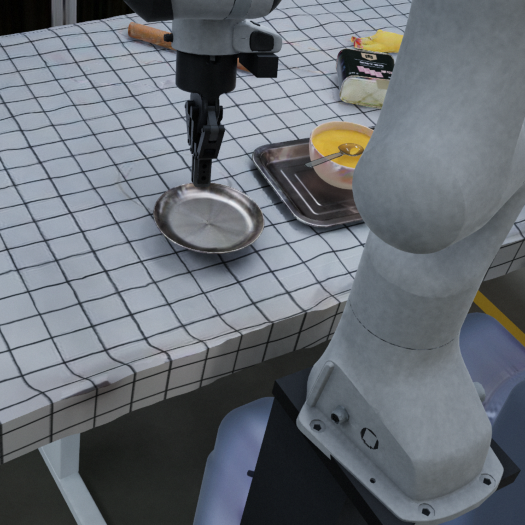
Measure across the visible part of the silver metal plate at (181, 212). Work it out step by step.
True size ≈ 13.9 cm
Opposite edges: (153, 218), (264, 218)
Size in pixels = 264 − 153 = 111 px
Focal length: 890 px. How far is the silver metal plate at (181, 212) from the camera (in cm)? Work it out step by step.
Distance = focal length × true size / size in pixels = 890 × 13.9 / 111 = 111.5 cm
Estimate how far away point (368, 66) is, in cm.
140.9
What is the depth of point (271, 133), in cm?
132.4
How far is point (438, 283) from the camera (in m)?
0.766
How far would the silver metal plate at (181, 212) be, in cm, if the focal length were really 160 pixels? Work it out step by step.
Distance = focal length × true size / size in pixels = 160 × 13.9 / 111 = 20.0 cm
